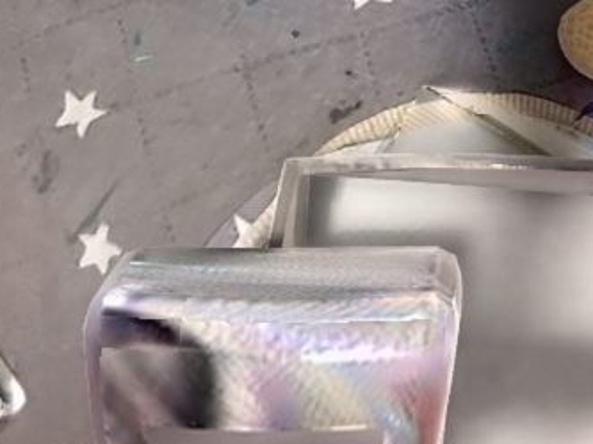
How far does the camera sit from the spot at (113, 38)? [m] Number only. 0.259
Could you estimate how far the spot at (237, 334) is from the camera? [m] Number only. 0.098
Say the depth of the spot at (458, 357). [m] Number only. 0.264
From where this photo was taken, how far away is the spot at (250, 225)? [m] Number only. 0.264
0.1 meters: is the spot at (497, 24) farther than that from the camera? Yes.
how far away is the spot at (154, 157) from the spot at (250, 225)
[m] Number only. 0.056
